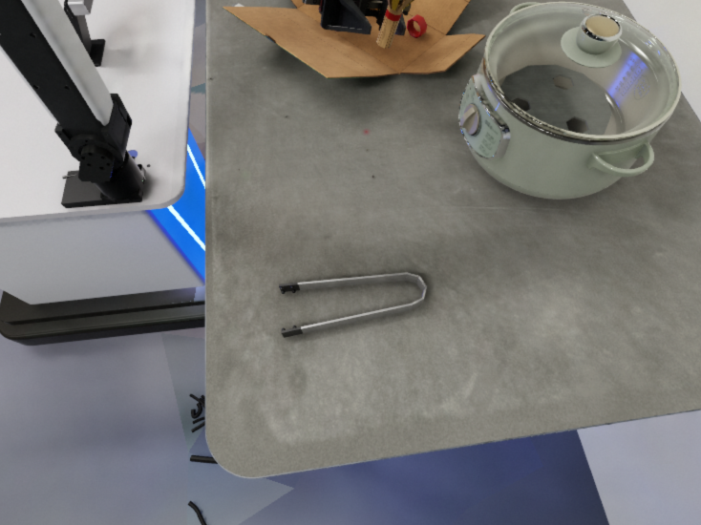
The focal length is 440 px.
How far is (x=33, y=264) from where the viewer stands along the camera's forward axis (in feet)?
3.299

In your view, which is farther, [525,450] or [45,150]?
[525,450]

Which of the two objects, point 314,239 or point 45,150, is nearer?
point 314,239

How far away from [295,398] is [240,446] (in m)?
0.080

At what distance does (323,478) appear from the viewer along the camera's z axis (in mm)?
1155

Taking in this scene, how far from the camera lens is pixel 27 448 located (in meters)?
1.196

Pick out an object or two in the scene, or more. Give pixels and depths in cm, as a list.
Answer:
- green pot [538,163]: 55.1 cm
- clear glass lid [569,48]: 52.0 cm

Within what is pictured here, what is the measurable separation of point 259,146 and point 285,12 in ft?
0.907

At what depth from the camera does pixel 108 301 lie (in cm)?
121.3

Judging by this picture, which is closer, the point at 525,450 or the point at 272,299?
the point at 272,299

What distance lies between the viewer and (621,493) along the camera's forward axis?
103.4 cm

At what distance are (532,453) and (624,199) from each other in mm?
817

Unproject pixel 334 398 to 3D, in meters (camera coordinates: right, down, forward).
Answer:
(-0.019, 0.161, 0.517)

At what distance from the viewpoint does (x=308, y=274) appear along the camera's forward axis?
0.586 metres

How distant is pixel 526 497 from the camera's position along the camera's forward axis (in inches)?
44.49

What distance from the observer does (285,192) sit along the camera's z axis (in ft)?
2.109

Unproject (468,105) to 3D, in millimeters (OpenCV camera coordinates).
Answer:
(157, -209, 583)

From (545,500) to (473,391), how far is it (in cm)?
84.0
